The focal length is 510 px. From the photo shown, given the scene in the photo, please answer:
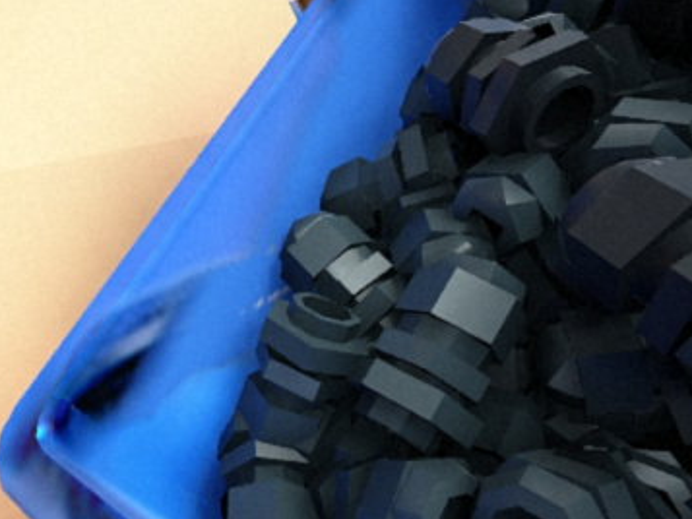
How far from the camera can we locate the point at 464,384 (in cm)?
8.8

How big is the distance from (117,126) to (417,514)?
0.178 m

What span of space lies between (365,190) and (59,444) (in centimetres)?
8.6

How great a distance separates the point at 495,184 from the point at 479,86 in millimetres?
19

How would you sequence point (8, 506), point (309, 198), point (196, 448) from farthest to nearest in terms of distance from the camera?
point (8, 506) → point (309, 198) → point (196, 448)

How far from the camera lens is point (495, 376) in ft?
0.344

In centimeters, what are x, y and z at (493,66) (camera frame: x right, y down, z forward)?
(2.4, -3.4, 10.5)

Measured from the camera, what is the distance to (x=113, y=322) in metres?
0.081

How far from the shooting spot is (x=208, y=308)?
0.102 m

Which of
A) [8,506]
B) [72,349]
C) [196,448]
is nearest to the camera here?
[72,349]

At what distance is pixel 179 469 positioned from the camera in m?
0.101

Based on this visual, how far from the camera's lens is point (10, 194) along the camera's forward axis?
154 millimetres

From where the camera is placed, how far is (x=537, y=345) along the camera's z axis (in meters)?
0.098

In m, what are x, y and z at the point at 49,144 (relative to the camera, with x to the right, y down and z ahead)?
(-0.105, -0.042, 0.166)

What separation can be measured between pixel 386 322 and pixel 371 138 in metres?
0.062

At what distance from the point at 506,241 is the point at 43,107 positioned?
156 mm

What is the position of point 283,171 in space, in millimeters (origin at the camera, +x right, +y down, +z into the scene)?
(-15, -20, 117)

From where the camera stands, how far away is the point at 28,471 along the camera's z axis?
0.064 m

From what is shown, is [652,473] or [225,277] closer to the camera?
[652,473]

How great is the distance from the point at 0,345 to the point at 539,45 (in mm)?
174

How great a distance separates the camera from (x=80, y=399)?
0.077 m

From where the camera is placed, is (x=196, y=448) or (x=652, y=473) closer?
(x=652, y=473)
